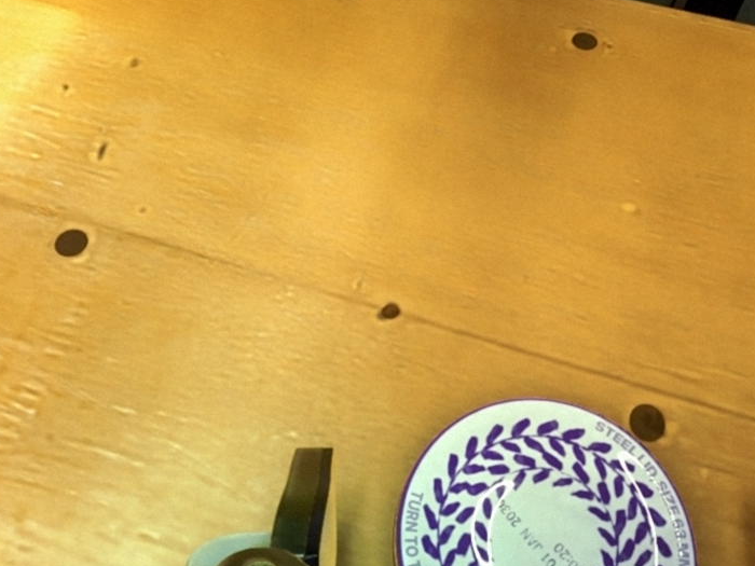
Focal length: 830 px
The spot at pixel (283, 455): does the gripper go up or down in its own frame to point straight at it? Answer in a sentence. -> Move the gripper down.
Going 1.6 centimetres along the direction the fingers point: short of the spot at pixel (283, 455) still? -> Yes.
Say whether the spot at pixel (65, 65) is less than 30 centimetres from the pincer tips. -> Yes.
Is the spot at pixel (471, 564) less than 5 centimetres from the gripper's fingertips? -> Yes.
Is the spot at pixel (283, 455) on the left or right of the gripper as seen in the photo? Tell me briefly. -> Looks like left.
